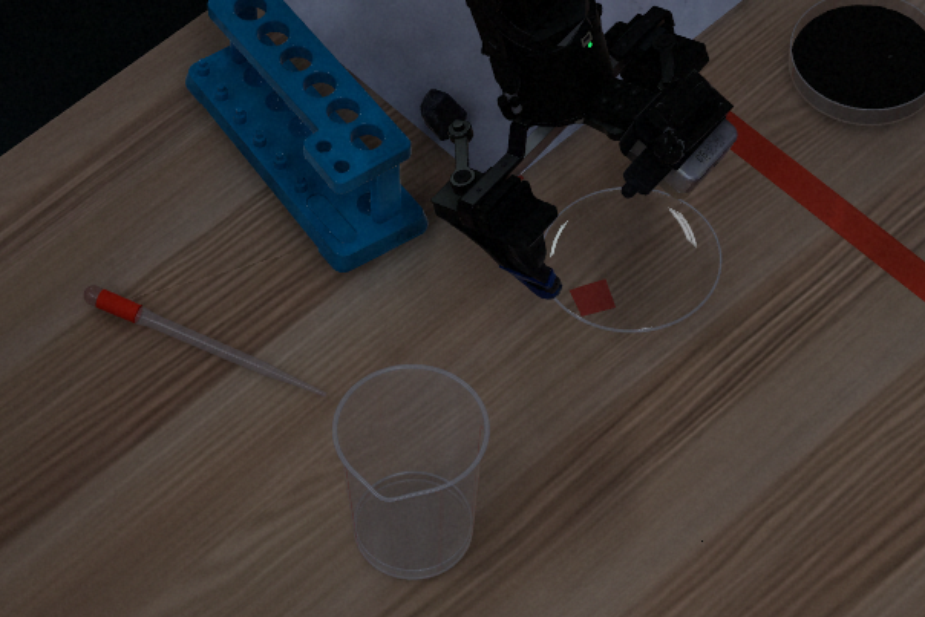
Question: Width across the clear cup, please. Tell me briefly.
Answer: Width-wise, the clear cup comes in at 0.2 feet.

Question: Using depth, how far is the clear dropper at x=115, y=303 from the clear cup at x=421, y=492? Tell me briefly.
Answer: Going straight from the clear dropper at x=115, y=303 to the clear cup at x=421, y=492 covers 0.8 feet.

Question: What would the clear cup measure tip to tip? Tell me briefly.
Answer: The longest measurement of the clear cup is around 0.4 feet.

